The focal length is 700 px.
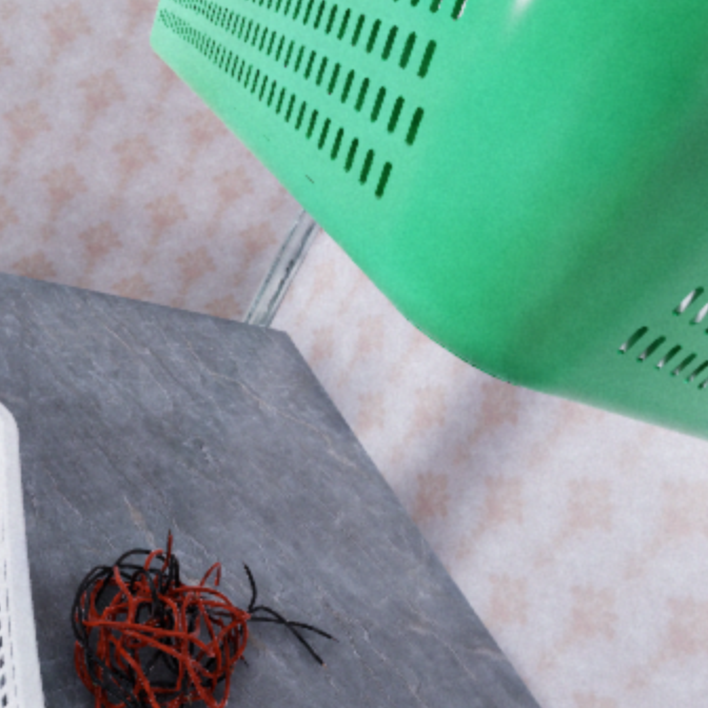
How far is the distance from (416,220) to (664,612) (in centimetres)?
49.4

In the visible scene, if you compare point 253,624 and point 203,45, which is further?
point 253,624

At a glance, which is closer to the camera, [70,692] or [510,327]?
[510,327]

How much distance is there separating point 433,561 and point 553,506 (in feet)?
0.47

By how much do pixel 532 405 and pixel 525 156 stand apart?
22.08 inches

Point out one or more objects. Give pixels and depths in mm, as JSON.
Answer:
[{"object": "green plastic basket", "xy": [584, 95], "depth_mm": 97}]

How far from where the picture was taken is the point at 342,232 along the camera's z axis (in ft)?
0.47

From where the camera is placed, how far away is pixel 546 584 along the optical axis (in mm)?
586

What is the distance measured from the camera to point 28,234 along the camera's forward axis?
816 millimetres

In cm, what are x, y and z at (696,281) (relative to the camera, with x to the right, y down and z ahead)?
(6.0, -1.4, 11.4)

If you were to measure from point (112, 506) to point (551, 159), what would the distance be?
501mm

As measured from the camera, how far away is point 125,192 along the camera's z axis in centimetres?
84.7

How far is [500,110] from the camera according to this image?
105 mm

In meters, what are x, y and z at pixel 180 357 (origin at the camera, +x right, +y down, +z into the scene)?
(-0.196, 0.002, 0.781)

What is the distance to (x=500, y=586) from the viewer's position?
0.62 m

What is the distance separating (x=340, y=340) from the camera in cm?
89.1

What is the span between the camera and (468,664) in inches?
22.13

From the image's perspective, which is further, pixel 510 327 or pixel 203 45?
pixel 203 45
